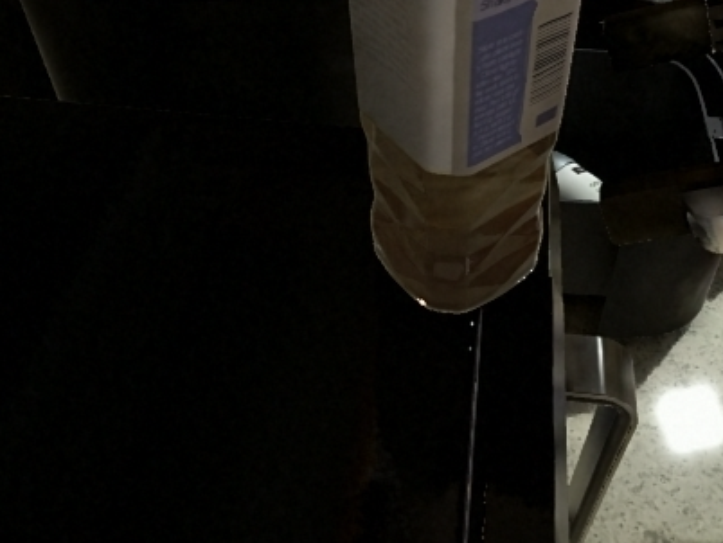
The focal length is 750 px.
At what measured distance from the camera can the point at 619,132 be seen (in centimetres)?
73.2

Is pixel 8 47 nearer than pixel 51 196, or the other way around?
pixel 51 196

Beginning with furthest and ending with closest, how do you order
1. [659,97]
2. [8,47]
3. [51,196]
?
[659,97] → [8,47] → [51,196]

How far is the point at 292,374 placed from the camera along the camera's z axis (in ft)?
0.956

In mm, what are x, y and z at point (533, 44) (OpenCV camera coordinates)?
(50, -66, 213)

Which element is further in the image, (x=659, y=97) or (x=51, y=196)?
(x=659, y=97)

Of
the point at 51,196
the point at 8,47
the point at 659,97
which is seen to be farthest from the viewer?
the point at 659,97

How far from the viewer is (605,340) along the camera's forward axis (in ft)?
1.040

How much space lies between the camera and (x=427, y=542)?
24.7cm

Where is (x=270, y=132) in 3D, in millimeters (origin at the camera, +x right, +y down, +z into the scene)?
(-43, -69, 382)

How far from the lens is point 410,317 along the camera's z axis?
305 mm

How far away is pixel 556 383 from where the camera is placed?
0.921 feet

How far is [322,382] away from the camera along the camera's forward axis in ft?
0.947

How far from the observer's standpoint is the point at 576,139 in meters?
0.748

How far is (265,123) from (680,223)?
23.2 centimetres

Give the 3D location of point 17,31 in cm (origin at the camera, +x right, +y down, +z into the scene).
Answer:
(-24.6, -17.6, 60.0)

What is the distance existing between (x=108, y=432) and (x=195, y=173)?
0.432 ft

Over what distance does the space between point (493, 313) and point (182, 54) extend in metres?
0.272

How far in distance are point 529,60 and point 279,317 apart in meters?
0.147

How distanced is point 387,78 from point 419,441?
0.414ft

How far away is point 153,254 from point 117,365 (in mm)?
55

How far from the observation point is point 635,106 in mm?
706
